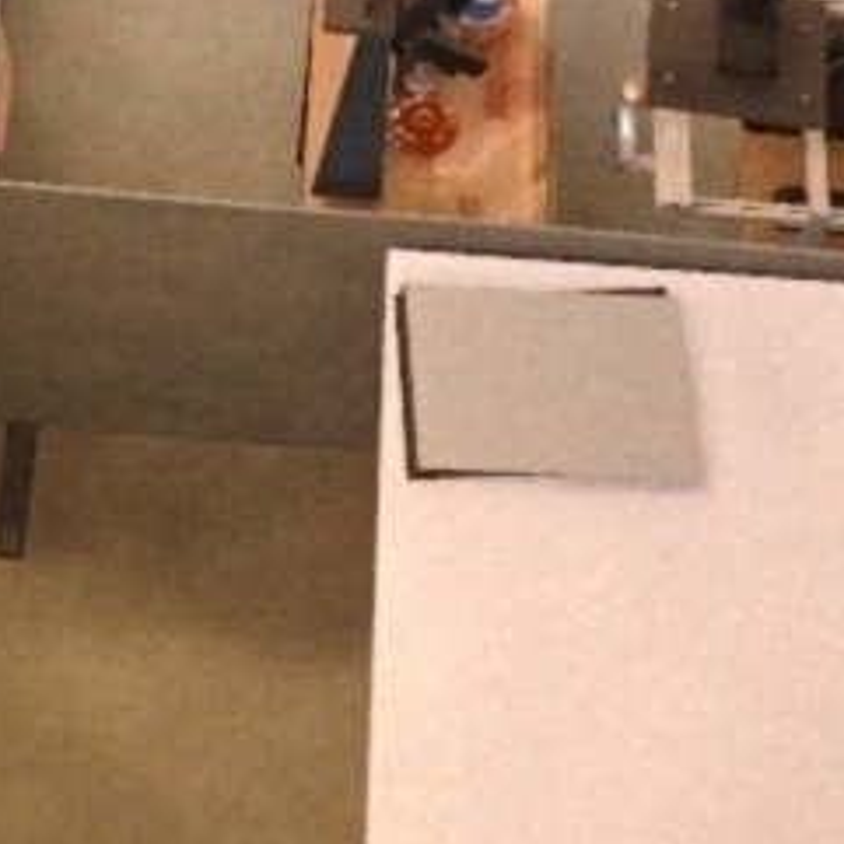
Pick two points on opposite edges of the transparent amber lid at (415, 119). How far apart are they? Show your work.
Real span: about 8.5 cm
Endpoints: (397, 101), (446, 150)
Span in pixels = sqrt((446 - 397)^2 + (150 - 101)^2) = 69 px
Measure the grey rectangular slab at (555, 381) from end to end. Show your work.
Real span: about 31.3 cm
Endpoints: (399, 381), (692, 381)
Span in pixels = 692 - 399 = 293 px
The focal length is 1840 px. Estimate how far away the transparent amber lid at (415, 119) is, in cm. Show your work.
Distance from the camera = focal length * real span / span in pixels = 1840 * 8.5 / 69 = 226.7 cm
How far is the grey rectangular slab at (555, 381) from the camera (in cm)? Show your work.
Distance from the camera = focal length * real span / span in pixels = 1840 * 31.3 / 293 = 196.6 cm
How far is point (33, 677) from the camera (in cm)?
245.4
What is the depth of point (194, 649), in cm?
249.9
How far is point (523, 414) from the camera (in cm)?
192.0
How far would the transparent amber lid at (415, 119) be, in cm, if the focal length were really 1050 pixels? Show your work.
Distance from the camera = focal length * real span / span in pixels = 1050 * 8.5 / 69 = 129.3 cm
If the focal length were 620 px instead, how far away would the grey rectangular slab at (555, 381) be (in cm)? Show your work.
Distance from the camera = focal length * real span / span in pixels = 620 * 31.3 / 293 = 66.2 cm
